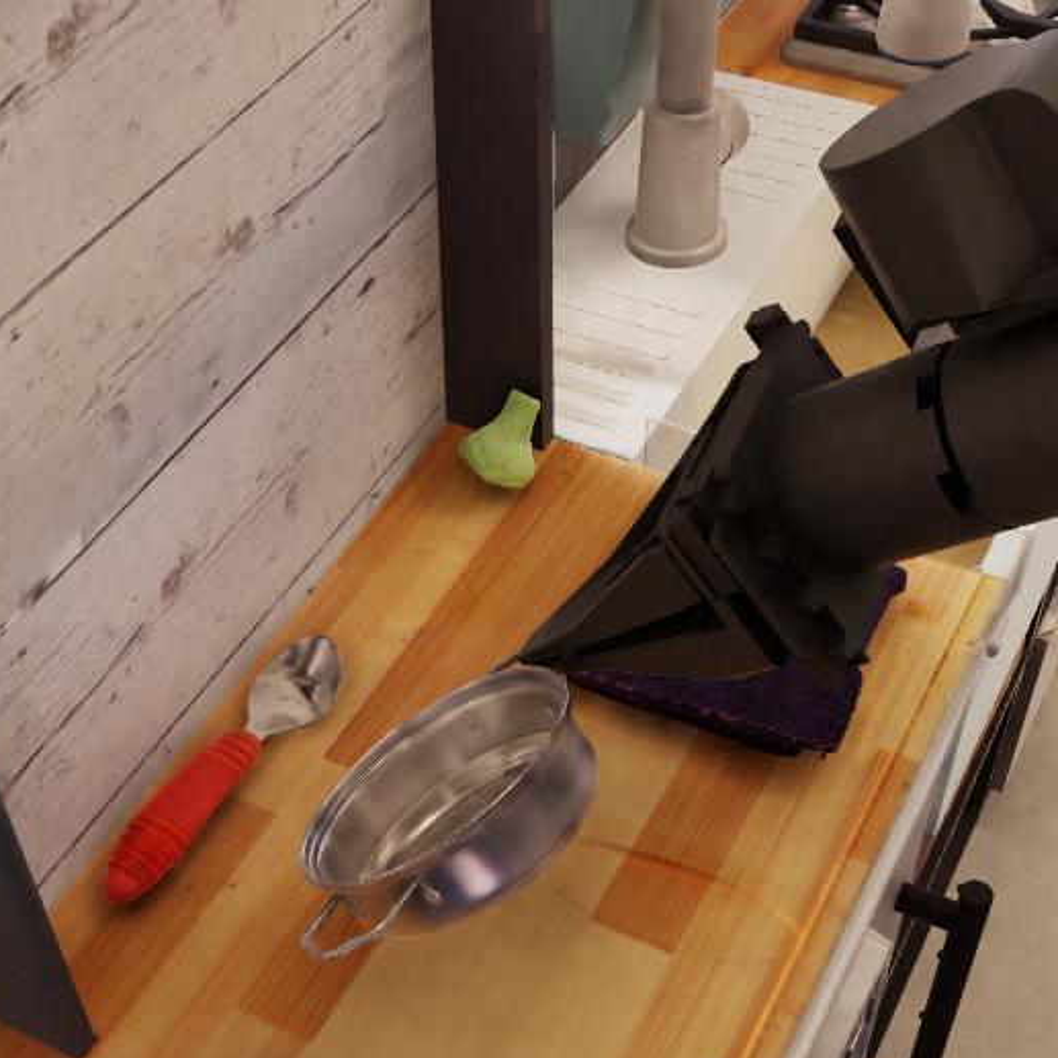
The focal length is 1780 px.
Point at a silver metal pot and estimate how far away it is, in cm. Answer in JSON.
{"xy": [420, 825], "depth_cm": 58.5}
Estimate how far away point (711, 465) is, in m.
0.51
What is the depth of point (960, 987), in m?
0.79
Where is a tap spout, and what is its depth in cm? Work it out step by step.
Location: (694, 29)
Endpoints: (659, 55), (716, 58)
Apparent size = √((716 − 659)² + (58 − 55)²) = 57 px
Real size ≈ 2.5 cm
Distance = focal length × real size ÷ apparent size = 1780 × 2.5 ÷ 57 = 78.1 cm
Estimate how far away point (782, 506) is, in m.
0.52
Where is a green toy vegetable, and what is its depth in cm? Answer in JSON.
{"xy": [508, 451], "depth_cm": 73.2}
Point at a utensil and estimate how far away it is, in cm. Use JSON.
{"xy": [150, 840], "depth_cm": 61.0}
